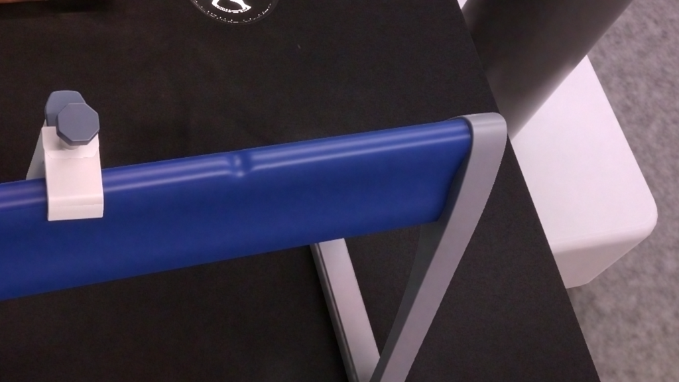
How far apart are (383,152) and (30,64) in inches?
15.06

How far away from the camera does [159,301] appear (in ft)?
2.373

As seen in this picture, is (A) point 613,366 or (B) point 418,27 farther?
(A) point 613,366

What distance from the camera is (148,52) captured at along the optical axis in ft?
2.678

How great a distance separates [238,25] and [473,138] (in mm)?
379

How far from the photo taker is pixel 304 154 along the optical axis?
0.495 m

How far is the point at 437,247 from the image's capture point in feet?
1.913

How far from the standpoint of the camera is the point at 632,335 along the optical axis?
1734 millimetres

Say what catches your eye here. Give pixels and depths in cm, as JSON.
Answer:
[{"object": "blue pipette stand", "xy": [220, 204], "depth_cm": 49.3}]

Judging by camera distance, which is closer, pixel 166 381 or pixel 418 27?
pixel 166 381

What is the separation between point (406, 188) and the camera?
0.544 m

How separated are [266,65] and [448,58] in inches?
6.84

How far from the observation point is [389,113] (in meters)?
0.862

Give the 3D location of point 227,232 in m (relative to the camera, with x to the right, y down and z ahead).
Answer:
(-0.057, 0.021, 0.512)

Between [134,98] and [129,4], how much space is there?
9.1 centimetres

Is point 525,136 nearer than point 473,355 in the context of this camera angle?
No

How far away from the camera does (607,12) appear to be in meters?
1.183

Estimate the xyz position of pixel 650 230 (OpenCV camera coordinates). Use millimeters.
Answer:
(476, 60, 1533)
